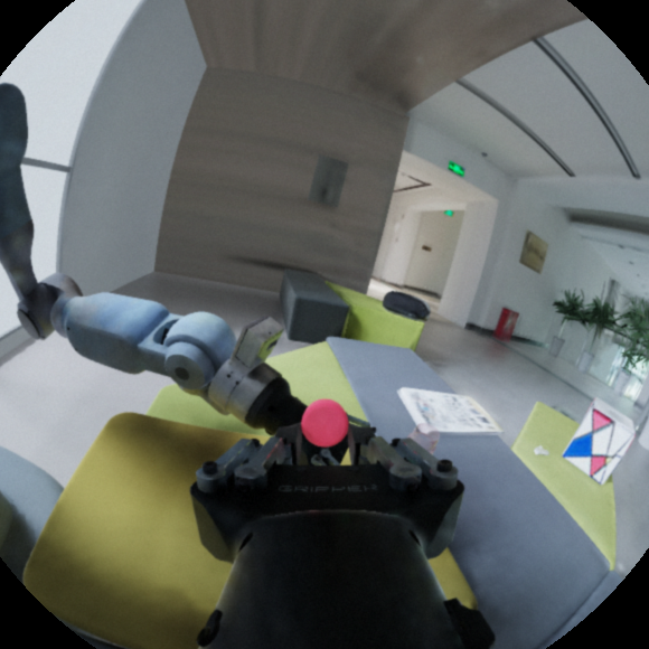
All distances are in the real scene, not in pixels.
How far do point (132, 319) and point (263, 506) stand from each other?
0.321 m

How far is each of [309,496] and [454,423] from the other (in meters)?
0.836

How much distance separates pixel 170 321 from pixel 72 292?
0.700 ft

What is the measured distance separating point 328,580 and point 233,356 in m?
0.267

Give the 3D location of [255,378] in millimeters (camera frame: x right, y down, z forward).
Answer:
(-73, 58, 284)

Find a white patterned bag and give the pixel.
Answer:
(602, 434)

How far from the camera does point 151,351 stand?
279mm

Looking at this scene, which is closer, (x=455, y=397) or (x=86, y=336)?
(x=86, y=336)

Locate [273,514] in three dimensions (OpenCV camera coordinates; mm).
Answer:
(-14, 54, 65)

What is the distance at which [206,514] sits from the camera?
2.53 inches

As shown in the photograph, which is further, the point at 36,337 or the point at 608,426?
the point at 608,426

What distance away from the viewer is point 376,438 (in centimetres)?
11.5

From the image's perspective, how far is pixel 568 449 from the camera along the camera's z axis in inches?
24.01

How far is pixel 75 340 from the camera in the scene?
27.9cm

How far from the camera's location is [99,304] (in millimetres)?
301

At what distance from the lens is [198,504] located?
0.067 m

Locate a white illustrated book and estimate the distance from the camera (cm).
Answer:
[452, 420], 77.7 cm

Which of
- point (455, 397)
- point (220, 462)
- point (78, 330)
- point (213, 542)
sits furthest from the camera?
point (455, 397)

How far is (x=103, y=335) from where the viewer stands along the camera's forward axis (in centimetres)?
26.8
